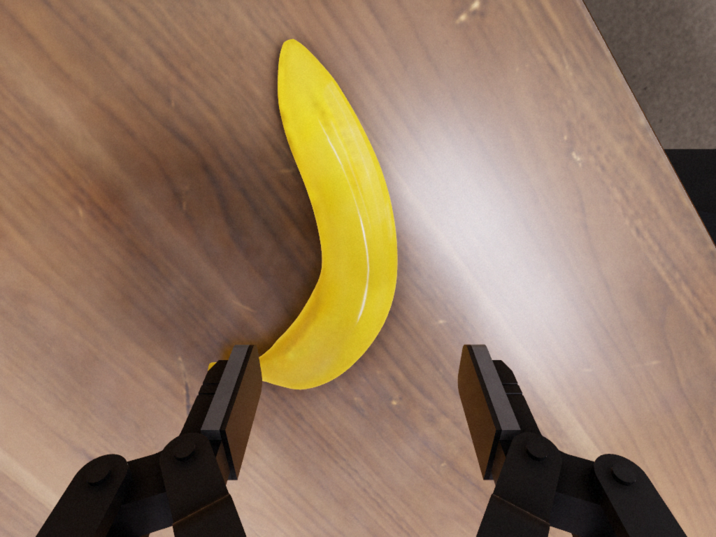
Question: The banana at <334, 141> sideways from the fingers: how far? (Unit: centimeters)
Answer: left 1.0

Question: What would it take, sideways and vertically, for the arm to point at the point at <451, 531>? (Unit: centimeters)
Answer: right 5.9 and down 17.5

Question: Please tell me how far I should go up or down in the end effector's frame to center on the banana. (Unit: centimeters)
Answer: up 6.3

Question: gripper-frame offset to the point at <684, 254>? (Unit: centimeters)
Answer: right 16.9, up 0.1 and forward 7.8

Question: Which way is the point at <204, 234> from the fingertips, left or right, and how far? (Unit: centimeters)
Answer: left 7.9

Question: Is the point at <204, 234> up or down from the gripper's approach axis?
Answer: up

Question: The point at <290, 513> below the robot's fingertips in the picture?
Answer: yes

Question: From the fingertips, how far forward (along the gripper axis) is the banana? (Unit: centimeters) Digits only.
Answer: 6.0

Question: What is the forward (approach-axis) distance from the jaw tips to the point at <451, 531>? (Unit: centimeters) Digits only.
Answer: 3.2

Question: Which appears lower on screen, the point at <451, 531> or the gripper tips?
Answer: the point at <451, 531>

